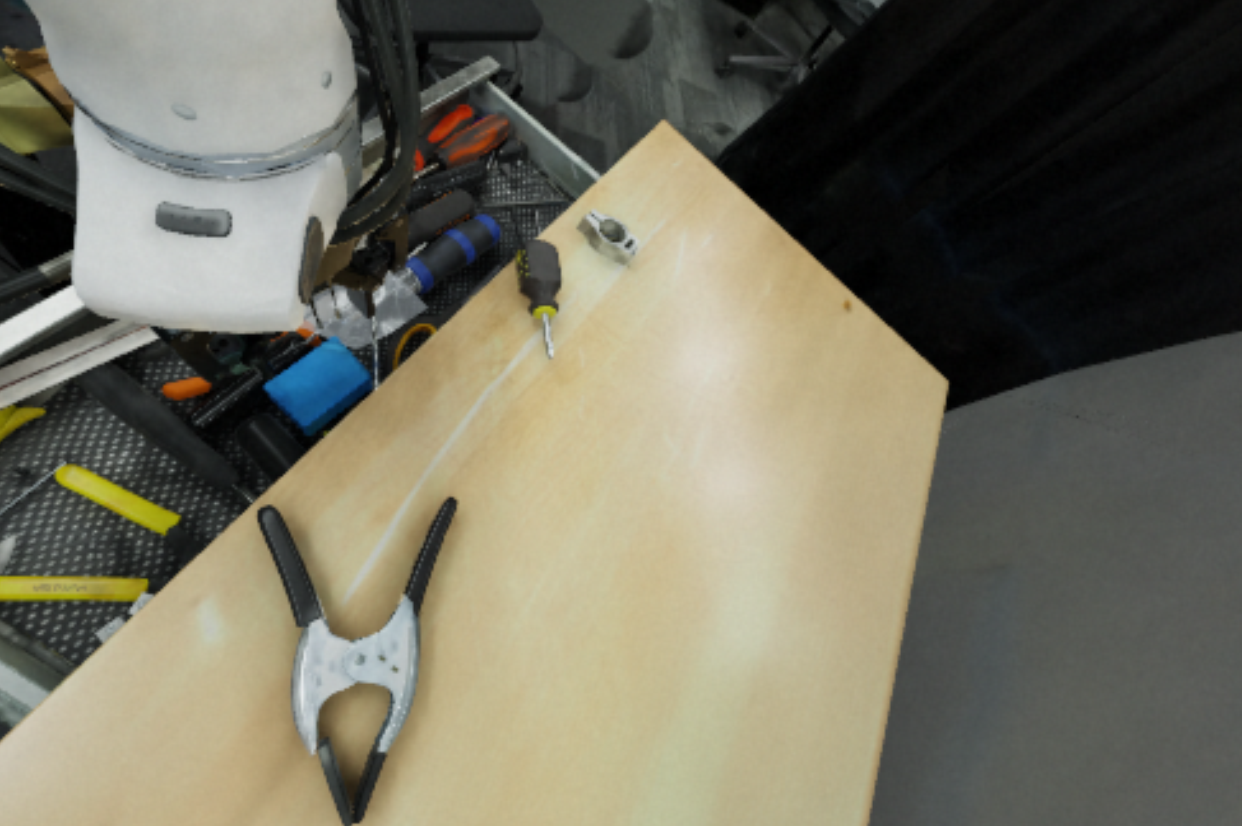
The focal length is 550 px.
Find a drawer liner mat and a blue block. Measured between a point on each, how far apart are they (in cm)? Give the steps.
Drawer liner mat: pixel (100, 437), depth ≈ 37.8 cm
Blue block: pixel (292, 391), depth ≈ 41.4 cm
Difference across the image ≈ 11.5 cm
Depth difference = 41.4 - 37.8 = 3.6 cm
Total distance = √(difference across the image² + depth difference²) = √(11.5² + 3.6²) = 12.1 cm
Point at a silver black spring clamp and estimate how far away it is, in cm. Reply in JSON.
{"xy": [378, 651], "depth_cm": 27.6}
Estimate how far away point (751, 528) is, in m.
0.44
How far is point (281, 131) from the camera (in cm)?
18.0
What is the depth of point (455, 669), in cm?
31.1
